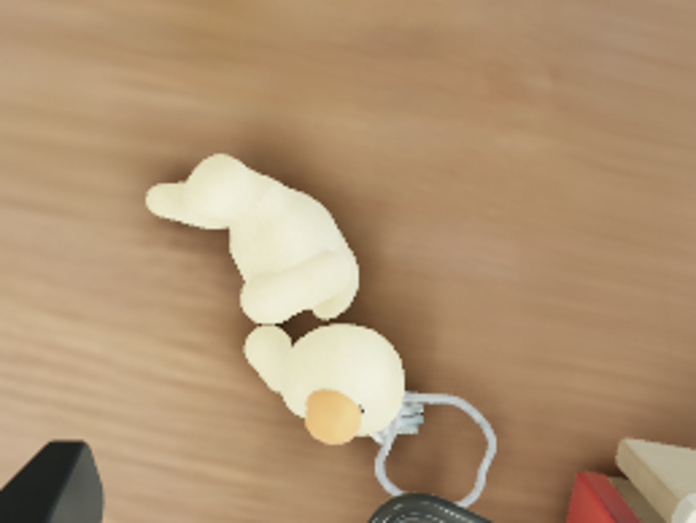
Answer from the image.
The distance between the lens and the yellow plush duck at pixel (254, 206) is 34.3cm.
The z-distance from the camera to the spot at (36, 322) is 37.0cm.
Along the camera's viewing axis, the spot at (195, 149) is 36.6cm out.
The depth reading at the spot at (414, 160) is 36.6cm.
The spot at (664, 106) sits 36.5cm from the camera.
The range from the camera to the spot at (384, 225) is 36.8cm.
